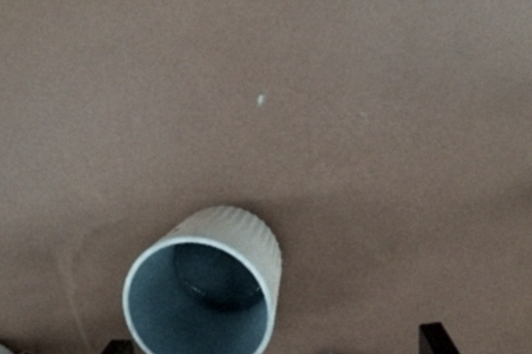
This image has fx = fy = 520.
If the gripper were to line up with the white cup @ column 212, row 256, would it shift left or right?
left
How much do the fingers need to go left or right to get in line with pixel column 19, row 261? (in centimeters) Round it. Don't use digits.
left by twenty-one centimetres
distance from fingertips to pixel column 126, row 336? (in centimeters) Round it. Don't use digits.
twenty-four centimetres
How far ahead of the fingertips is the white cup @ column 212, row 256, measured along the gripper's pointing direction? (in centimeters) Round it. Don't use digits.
eighteen centimetres
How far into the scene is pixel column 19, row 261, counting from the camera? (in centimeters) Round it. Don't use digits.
thirty-four centimetres
